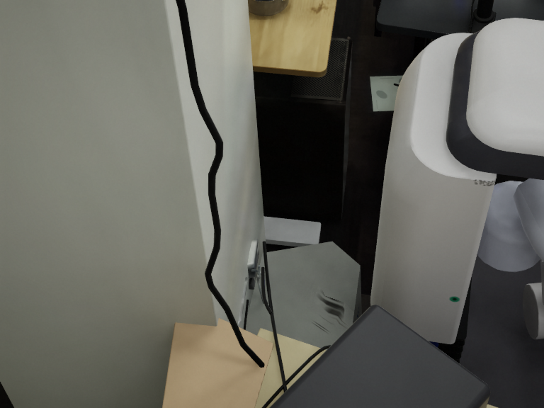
depth of the point at (321, 163)
Answer in m. No need to be exact. Number only. -> 2.9
Which is farther away in this picture, the point at (370, 156) or the point at (465, 305)? -> point at (370, 156)
Give me the range from the camera to the point at (369, 78). Answer in m. No need to be exact. Number only. -> 3.5
How far does the point at (357, 132) lie from the point of view of this shot, in m? No need to be exact. Number only. -> 3.3
Along the viewing direction, how far away is the point at (512, 325), in m? No need to be exact. Number only. -> 2.6
